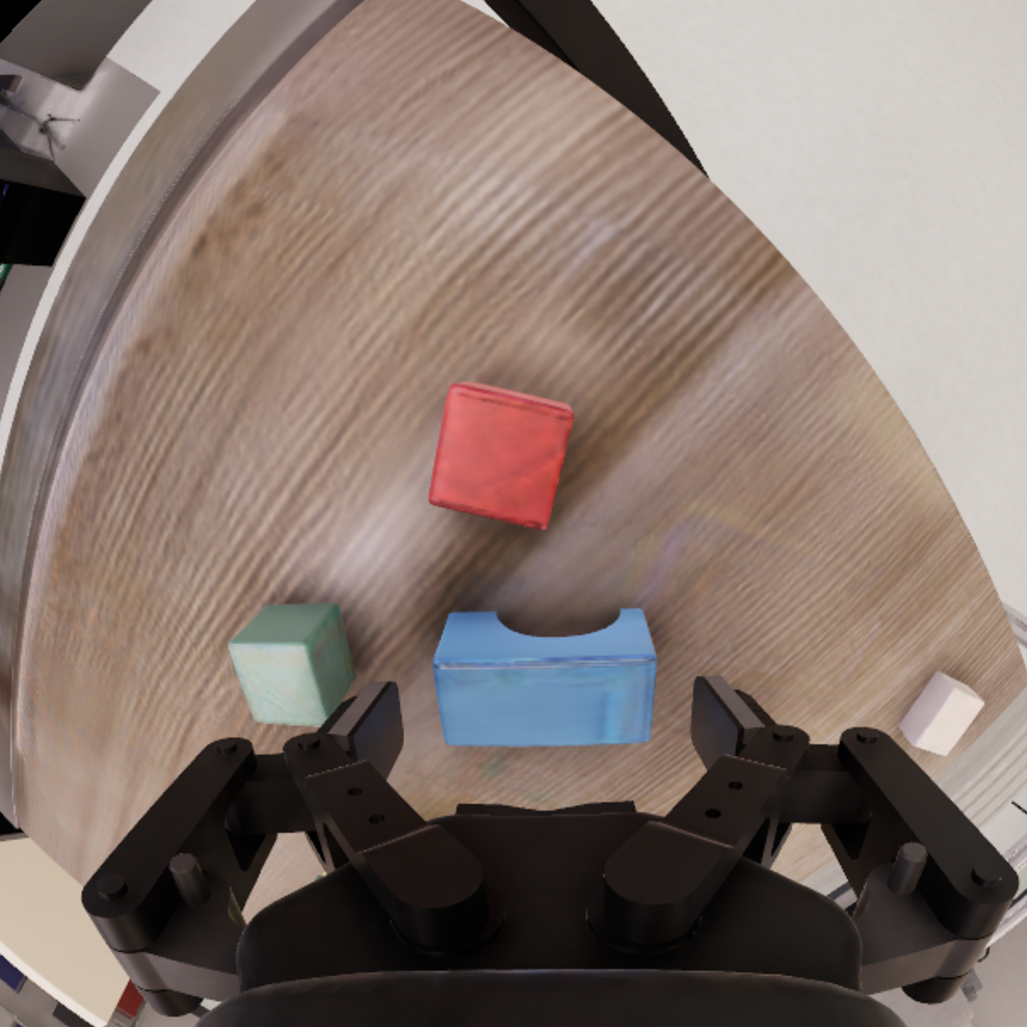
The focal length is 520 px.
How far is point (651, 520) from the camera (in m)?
0.154
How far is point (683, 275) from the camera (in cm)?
13.0
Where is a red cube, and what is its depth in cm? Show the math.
Position in the image: (493, 452)
Opposite edges: (484, 517), (513, 391)
Size in the image = √((513 − 484)² + (517 − 391)²) = 129 px
Physical size ≈ 3.0 cm
Depth = focal length × physical size ÷ size in the image = 520 × 3.0 ÷ 129 = 12.1 cm
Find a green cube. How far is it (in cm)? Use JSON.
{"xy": [273, 648], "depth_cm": 13.3}
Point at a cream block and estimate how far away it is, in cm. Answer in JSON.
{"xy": [934, 705], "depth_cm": 17.1}
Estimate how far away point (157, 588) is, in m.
0.158
